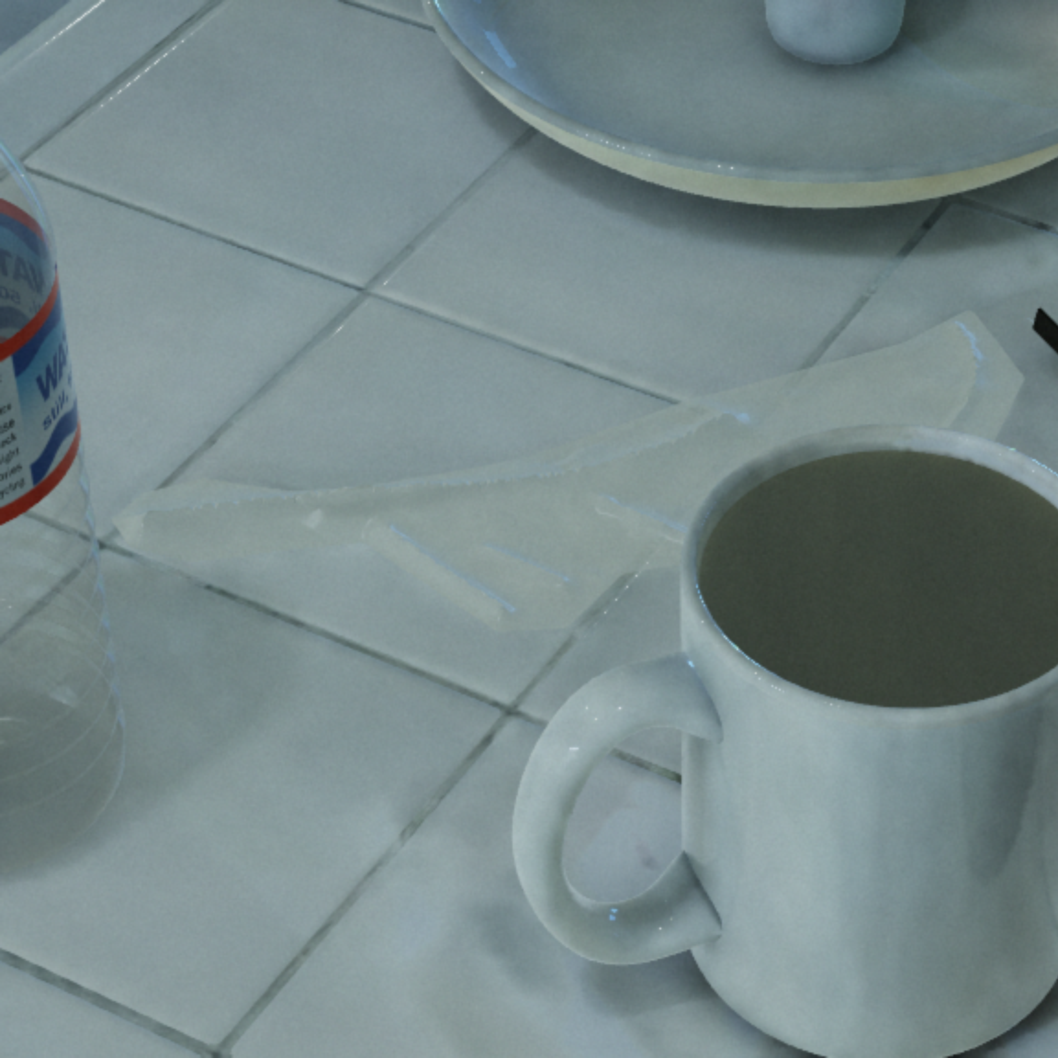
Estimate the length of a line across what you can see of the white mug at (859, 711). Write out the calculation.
Actual size ≈ 12.4 cm
Edges: (733, 1010), (977, 436)
Size in the image = √((977 − 733)² + (1010 − 436)²) = 624 px
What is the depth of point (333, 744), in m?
0.72
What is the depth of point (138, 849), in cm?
69.2
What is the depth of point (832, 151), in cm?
87.3
